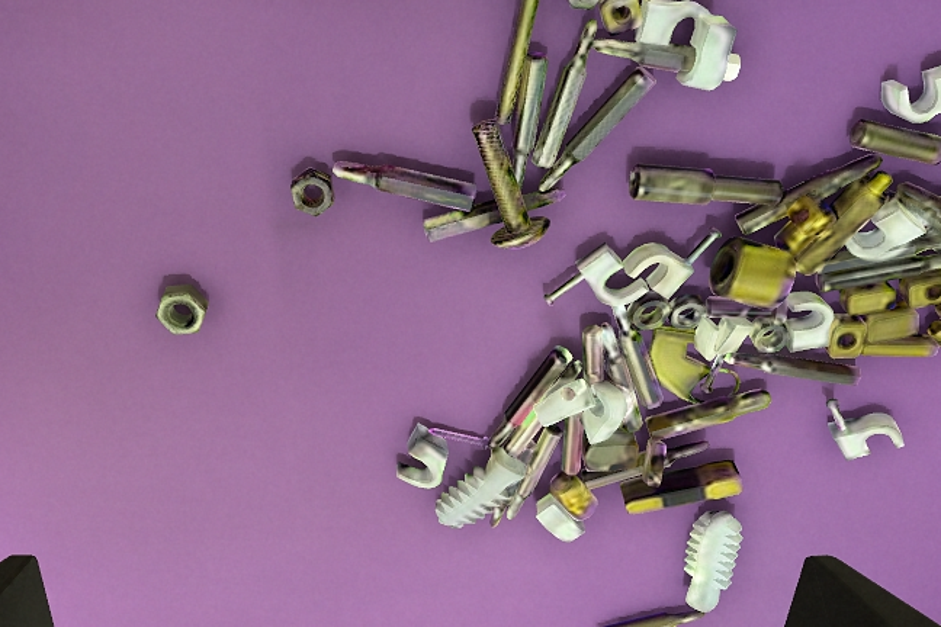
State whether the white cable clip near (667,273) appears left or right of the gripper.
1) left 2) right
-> 2) right
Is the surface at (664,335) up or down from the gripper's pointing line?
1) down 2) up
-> 1) down
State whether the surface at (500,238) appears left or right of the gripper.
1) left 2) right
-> 2) right
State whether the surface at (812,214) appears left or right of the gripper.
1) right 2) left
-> 1) right
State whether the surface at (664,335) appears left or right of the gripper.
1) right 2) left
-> 1) right
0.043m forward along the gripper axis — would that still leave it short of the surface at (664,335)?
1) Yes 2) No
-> 1) Yes
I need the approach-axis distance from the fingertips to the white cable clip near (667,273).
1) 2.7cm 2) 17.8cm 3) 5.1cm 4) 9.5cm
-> 4) 9.5cm
